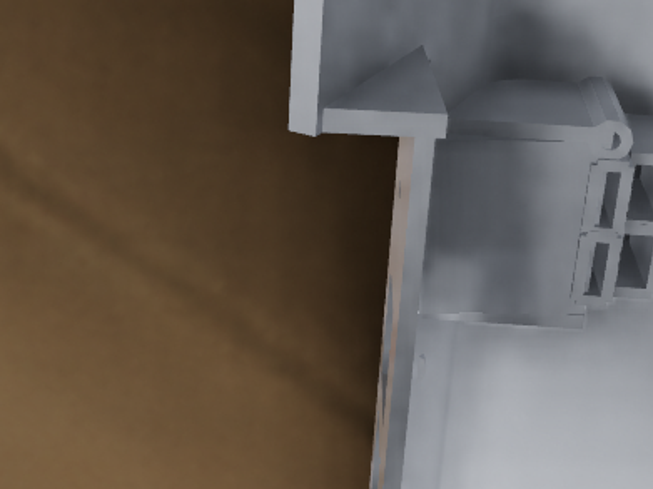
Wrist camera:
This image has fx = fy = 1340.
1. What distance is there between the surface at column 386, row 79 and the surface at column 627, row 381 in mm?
About 63 millimetres apart.
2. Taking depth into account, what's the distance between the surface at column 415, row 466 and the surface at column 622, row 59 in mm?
That's roughly 50 millimetres.
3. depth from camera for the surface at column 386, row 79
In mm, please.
Maybe 112 millimetres.
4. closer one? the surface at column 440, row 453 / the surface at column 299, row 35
The surface at column 299, row 35 is closest.
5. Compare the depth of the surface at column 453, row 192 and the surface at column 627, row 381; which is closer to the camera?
That would be the surface at column 453, row 192.
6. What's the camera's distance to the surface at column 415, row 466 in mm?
The camera is 151 millimetres from the surface at column 415, row 466.
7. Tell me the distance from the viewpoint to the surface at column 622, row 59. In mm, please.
Depth: 141 millimetres.
